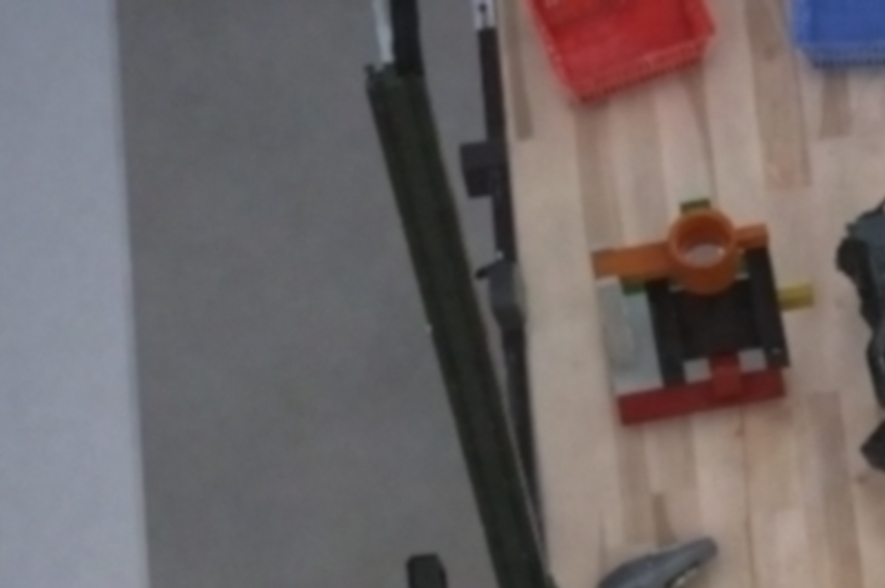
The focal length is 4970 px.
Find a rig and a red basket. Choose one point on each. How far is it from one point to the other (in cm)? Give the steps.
Rig: pixel (707, 339), depth: about 436.8 cm
Red basket: pixel (611, 50), depth: about 463.0 cm
Gap across the image: about 29.9 cm
Depth gap = 463.0 - 436.8 = 26.2 cm
Straight-line distance = sqrt(gap across the image^2 + depth gap^2) = sqrt(29.9^2 + 26.2^2) = 39.8 cm
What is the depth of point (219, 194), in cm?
560.0
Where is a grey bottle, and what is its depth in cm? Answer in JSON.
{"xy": [681, 566], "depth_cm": 434.4}
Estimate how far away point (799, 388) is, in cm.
445.4
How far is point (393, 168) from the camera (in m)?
3.462
